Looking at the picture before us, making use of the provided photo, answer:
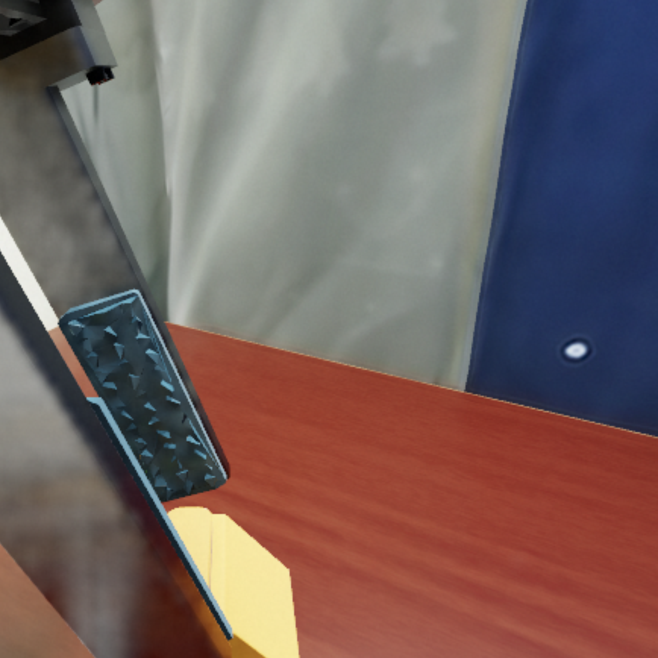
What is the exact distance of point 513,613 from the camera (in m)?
0.271

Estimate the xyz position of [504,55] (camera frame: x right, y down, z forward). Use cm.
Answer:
(9.8, -15.8, 40.4)

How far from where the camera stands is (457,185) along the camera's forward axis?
17.32 inches

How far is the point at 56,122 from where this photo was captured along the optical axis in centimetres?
10.1

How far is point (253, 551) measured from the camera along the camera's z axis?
0.128 metres

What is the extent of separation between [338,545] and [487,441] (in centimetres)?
15.2

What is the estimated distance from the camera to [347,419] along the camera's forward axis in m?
0.423

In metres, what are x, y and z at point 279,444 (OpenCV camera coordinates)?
(-0.039, 0.086, 0.385)

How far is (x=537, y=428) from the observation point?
1.413ft

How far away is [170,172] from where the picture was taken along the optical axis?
1.937 ft

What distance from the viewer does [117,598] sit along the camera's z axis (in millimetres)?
75

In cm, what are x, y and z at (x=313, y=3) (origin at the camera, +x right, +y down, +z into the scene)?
(-2.0, -21.3, 43.4)

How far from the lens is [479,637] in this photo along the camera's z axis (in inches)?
10.07
